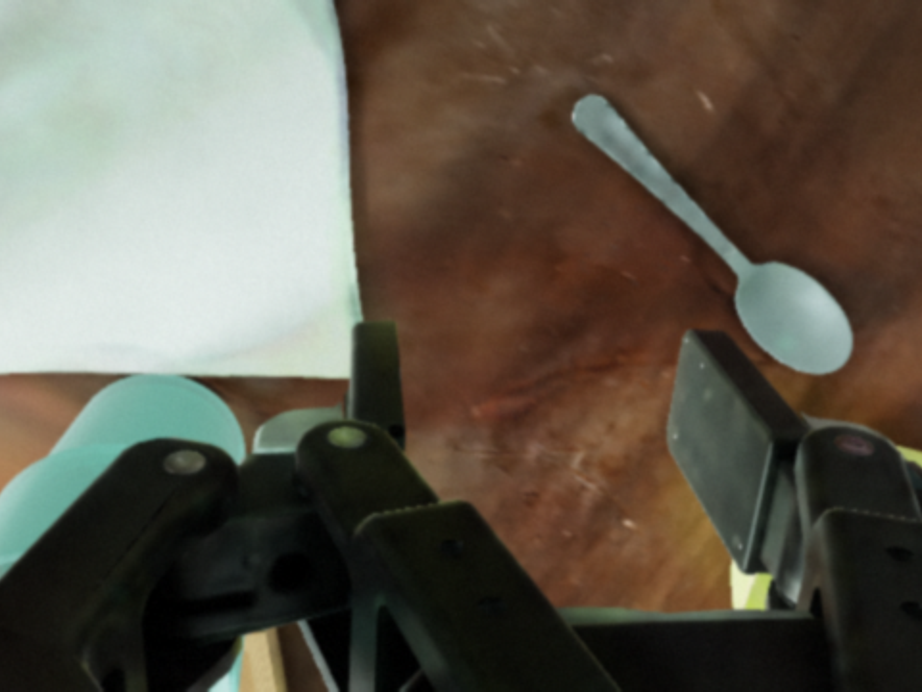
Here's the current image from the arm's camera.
tip-to-point at (919, 444) offset: Right 19 cm / down 13 cm / forward 20 cm.
the spoon near (801, 329) depth value: 39 cm.
the point at (298, 110) relative offset (hand frame): Left 5 cm / up 0 cm / forward 21 cm.
the spoon near (801, 329) side relative to gripper (left/right): Right.
the point at (68, 58) vertical offset from gripper line, gripper frame: Up 2 cm.
the point at (68, 58) horizontal side vs hand: Left.
